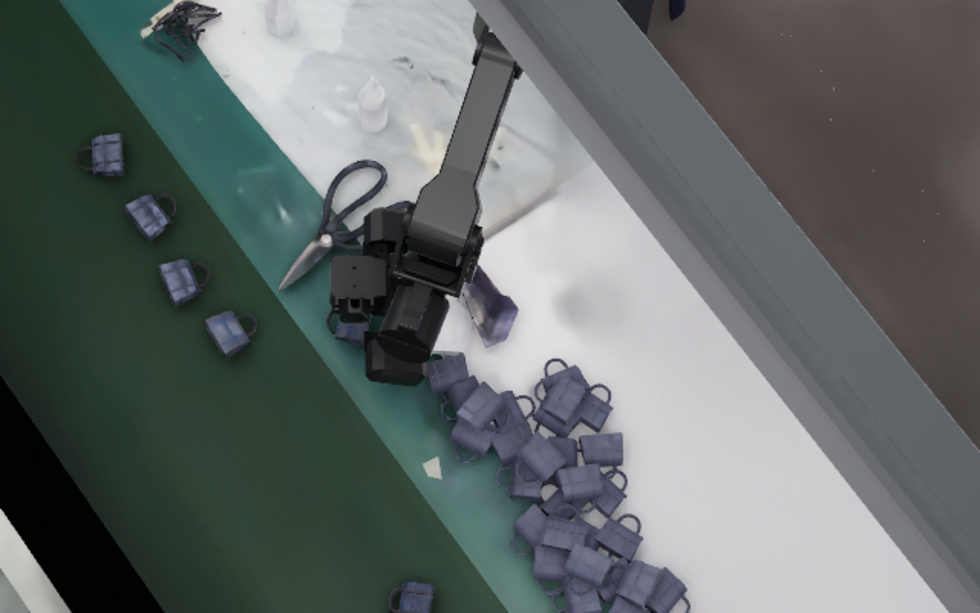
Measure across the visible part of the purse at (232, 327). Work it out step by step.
True size ~ 4.5 cm
Endpoints: (223, 311), (243, 346)
Size in the image = sqrt((243 - 223)**2 + (346 - 311)**2) = 40 px
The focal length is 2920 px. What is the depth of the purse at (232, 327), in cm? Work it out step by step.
Depth = focal length * true size / size in the image = 2920 * 4.5 / 40 = 328.5 cm
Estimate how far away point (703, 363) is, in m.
3.146
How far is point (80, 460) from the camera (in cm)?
307.5
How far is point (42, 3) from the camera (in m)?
3.273
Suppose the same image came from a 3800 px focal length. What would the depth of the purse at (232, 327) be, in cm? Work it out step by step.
Depth = focal length * true size / size in the image = 3800 * 4.5 / 40 = 427.5 cm
